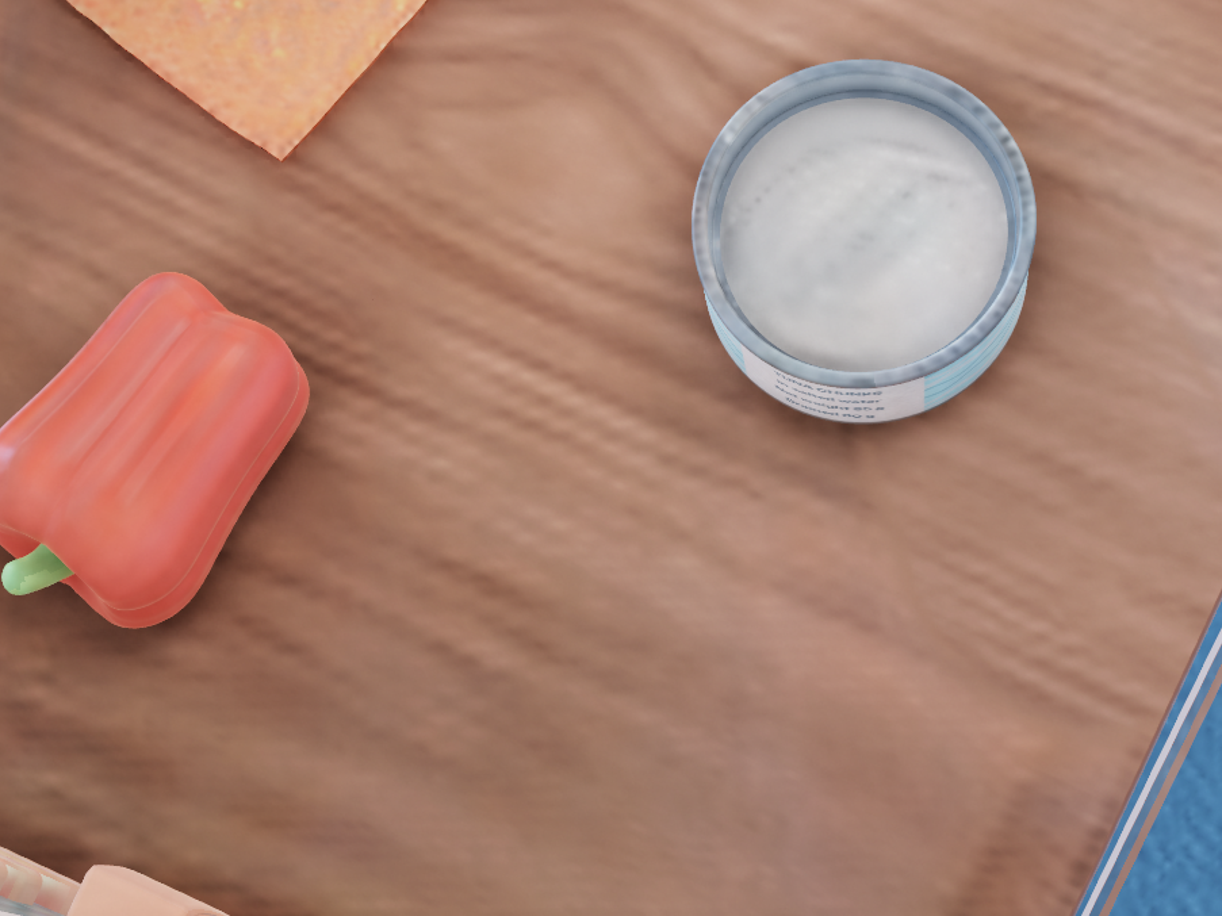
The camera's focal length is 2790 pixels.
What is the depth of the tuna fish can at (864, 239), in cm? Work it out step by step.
Physical size ≈ 7.1 cm
Opposite edges: (864, 59), (864, 424)
Apparent size = 424 - 59 = 365 px
Distance = focal length · physical size / apparent size = 2790 · 7.1 / 365 = 54.3 cm
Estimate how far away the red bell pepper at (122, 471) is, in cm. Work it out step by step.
Physical size ≈ 6.4 cm
Opposite edges: (47, 587), (227, 311)
Apparent size = √((227 - 47)² + (587 - 311)²) = 330 px
Distance = focal length · physical size / apparent size = 2790 · 6.4 / 330 = 54.1 cm
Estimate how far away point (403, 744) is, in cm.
55.2
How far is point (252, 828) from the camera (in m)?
0.55
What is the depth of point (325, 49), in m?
0.59
